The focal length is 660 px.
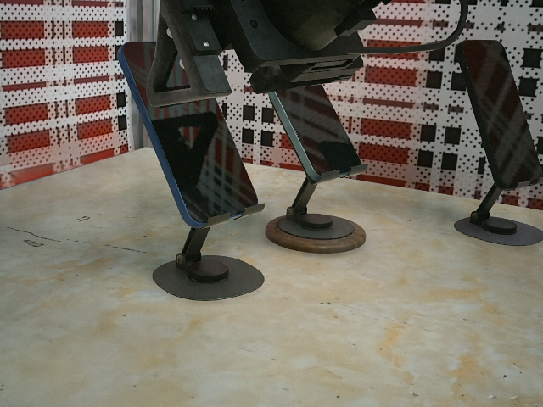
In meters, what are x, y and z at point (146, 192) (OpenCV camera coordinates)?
(-0.141, -0.013, 0.739)

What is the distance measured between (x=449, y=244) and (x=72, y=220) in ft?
1.184

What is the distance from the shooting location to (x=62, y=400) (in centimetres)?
35.3

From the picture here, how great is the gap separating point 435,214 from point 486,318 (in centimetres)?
24.6

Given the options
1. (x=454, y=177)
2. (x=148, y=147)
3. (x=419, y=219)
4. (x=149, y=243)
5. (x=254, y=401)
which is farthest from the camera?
(x=148, y=147)

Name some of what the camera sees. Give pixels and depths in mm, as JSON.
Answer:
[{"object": "dark phone stand", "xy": [196, 274], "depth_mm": 503}, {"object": "round phone stand", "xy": [498, 232], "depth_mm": 648}, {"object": "black smartphone", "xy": [478, 74], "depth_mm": 622}]

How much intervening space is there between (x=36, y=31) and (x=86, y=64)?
0.095m

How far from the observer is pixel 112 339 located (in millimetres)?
418

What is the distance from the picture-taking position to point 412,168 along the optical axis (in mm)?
868

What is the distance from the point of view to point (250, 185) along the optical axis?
0.507m

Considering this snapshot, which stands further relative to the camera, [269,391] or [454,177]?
[454,177]

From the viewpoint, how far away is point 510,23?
0.775m

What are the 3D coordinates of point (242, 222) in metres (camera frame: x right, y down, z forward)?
(-0.029, 0.019, 0.651)

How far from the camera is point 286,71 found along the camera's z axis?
0.418 meters

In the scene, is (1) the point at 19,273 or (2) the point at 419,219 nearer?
(1) the point at 19,273

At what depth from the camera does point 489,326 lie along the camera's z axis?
46.2 cm

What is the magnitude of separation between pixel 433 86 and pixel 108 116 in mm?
459

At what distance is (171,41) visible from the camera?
0.411 meters
